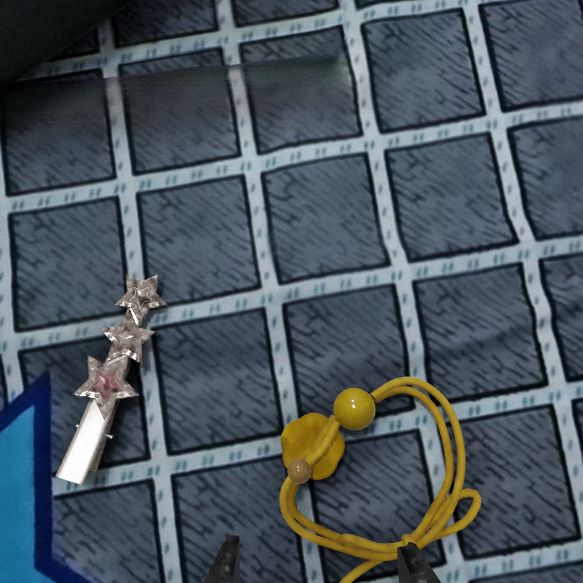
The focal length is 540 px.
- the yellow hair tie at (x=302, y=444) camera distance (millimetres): 151
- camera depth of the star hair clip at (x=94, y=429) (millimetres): 149
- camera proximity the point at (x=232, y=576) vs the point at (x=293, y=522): point at (x=232, y=576)
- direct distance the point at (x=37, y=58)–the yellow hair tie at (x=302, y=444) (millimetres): 143
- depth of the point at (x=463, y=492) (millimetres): 150
